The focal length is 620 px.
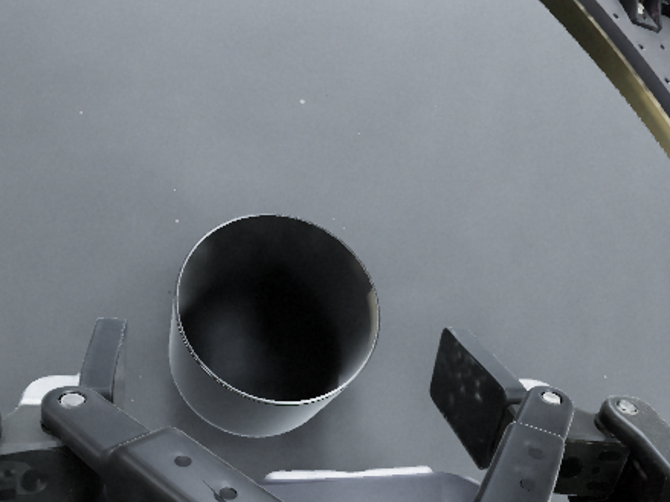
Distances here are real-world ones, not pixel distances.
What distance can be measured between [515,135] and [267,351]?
17.4 centimetres

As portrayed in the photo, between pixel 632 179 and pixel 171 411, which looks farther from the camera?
pixel 632 179

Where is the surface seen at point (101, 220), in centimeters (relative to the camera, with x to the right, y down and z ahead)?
(-8.3, -1.1, 21.1)

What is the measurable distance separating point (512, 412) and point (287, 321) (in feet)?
0.298

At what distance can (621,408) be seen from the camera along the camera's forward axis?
0.419 ft

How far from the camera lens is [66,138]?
0.737 feet

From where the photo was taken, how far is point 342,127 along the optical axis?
0.267 meters

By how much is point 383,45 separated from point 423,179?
0.277ft

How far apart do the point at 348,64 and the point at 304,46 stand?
23 mm

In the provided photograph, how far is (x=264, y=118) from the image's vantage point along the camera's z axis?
0.257 m

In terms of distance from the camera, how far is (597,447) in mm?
125

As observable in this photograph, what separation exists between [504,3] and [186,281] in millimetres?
298

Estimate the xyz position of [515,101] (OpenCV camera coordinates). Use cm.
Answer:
(9.7, -7.7, 31.3)

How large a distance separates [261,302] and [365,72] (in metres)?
0.140

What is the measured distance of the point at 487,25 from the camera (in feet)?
1.131

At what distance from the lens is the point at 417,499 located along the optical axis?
0.311ft

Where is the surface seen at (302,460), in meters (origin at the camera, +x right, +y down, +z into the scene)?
(-0.009, 0.066, 0.190)

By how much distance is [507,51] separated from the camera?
0.336 meters

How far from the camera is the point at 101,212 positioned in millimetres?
213
